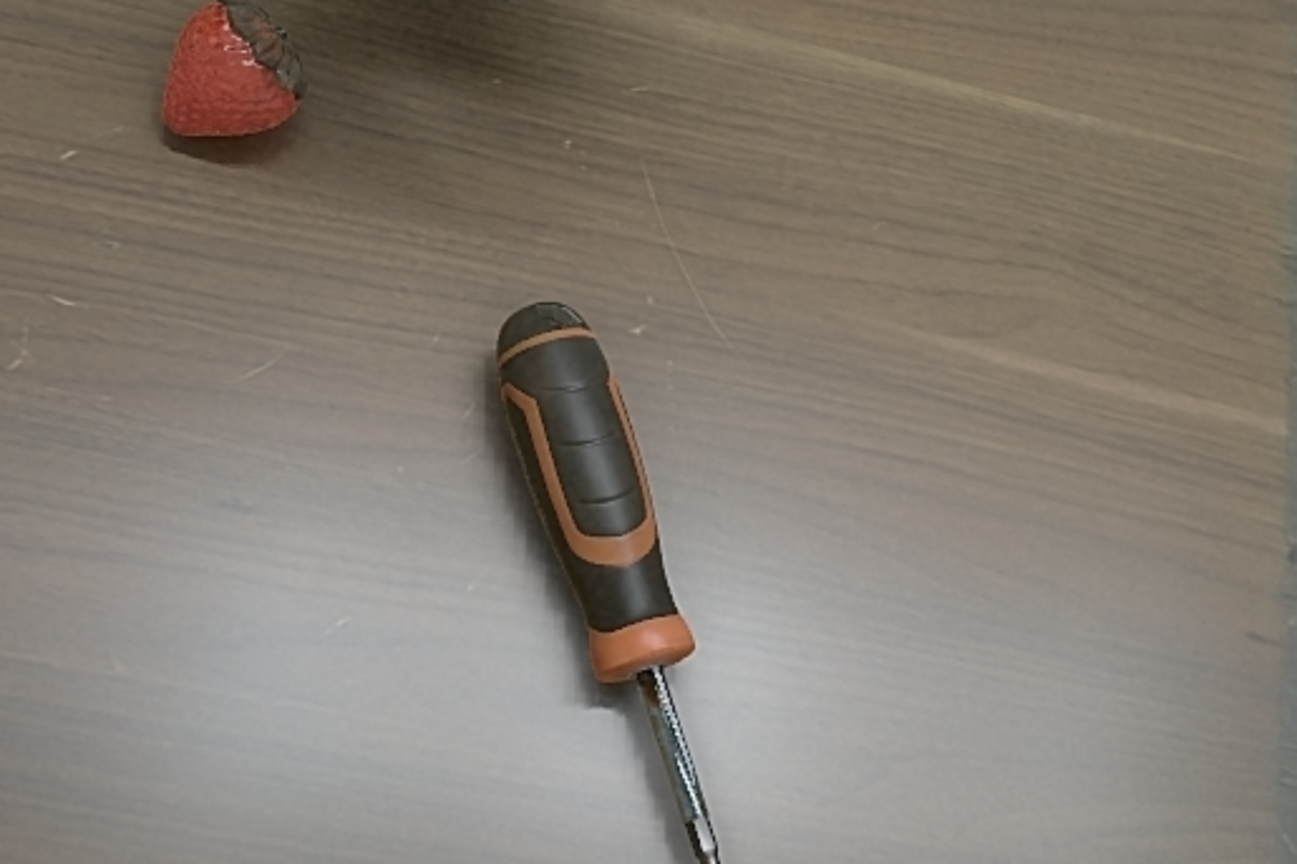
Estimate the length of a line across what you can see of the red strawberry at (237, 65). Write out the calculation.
Real size ≈ 4.1 cm
Edges: (171, 65), (301, 65)
Apparent size = 301 - 171 = 130 px
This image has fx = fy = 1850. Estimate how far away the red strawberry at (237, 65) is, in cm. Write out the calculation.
Depth = focal length · real size / apparent size = 1850 · 4.1 / 130 = 58.3 cm
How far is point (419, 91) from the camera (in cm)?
64.1
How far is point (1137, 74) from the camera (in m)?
0.706
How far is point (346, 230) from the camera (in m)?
0.617
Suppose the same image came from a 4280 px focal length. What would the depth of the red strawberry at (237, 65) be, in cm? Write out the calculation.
Depth = focal length · real size / apparent size = 4280 · 4.1 / 130 = 135.0 cm
